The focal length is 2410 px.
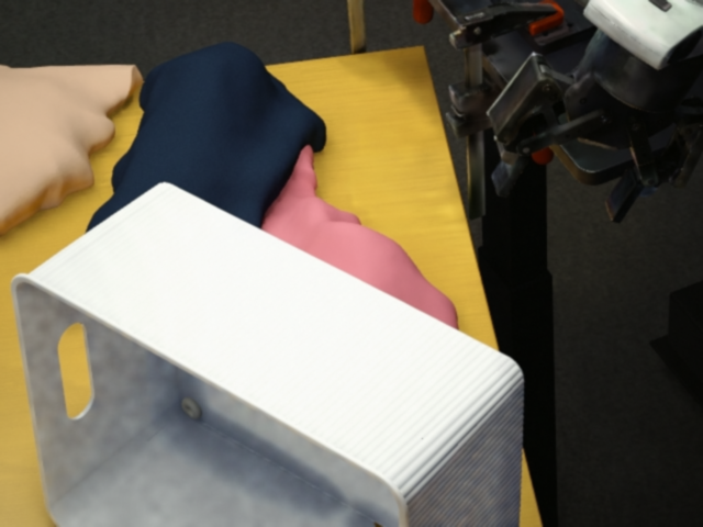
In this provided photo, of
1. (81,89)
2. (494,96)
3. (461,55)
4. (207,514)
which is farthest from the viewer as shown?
(461,55)

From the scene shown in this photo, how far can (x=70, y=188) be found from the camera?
2.31 metres

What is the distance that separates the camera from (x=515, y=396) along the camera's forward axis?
176.3 cm

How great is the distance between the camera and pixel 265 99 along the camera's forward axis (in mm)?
2293

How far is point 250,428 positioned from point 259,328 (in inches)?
10.63

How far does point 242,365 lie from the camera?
1755mm

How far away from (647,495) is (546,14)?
0.97 metres

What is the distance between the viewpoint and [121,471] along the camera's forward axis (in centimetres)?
205.3

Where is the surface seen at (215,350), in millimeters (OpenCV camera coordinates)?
(-99, 64, 1767)

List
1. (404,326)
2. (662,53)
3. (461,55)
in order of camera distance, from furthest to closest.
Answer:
(461,55)
(404,326)
(662,53)

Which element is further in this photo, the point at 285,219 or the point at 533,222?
the point at 533,222

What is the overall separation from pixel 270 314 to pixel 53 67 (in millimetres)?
697

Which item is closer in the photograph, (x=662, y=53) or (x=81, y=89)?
(x=662, y=53)

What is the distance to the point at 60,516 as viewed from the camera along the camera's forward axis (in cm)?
201.6

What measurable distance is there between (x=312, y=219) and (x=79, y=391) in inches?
10.35

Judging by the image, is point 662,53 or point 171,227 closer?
point 662,53

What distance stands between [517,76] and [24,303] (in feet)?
1.50

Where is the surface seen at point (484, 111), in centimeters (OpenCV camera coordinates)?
(12.2, -13.9, 219.4)

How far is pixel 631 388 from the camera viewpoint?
3094 mm

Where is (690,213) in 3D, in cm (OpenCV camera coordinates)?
(46.7, -6.9, 332.1)

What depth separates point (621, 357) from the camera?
3.13 m

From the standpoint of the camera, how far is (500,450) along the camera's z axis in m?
1.78

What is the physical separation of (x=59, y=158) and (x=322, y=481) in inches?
18.36
